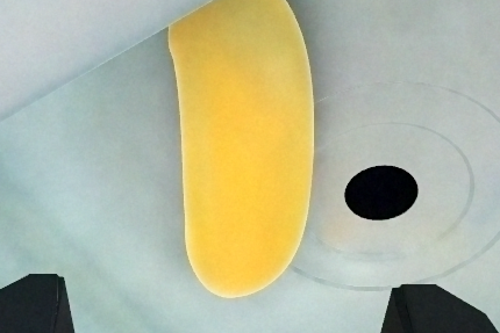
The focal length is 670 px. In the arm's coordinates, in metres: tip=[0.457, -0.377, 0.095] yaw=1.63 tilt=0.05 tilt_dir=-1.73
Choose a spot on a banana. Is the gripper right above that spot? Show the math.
Banana: pixel (250, 100)
Where the gripper would land: (231, 199)
Error right in the image ~ 0.003 m
Error up in the image ~ 0.021 m
Image right, in the arm's axes = (cos(yaw), sin(yaw)) = (cos(1.63), sin(1.63)) = (-0.059, 0.998)
Image up, in the arm's axes = (-sin(yaw), cos(yaw)) = (-0.998, -0.059)
Move = error right * image right + error up * image up = 0.003 * (-0.059, 0.998) + 0.021 * (-0.998, -0.059) = (-0.021, 0.002) m
Target = tip + move = (0.457, -0.377) + (-0.021, 0.002) = (0.436, -0.375) m
Length of the move = sqrt((-0.021)**2 + 0.002**2) = 0.021 m
Lined up (within 0.02 m)? 0.021 >= 0.02, so no
